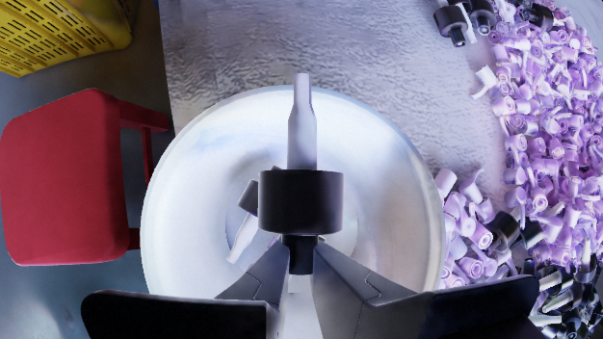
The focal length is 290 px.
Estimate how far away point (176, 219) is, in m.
0.165
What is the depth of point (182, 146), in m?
0.143
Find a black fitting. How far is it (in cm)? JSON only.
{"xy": [314, 200], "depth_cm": 8.8}
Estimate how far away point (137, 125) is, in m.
0.507
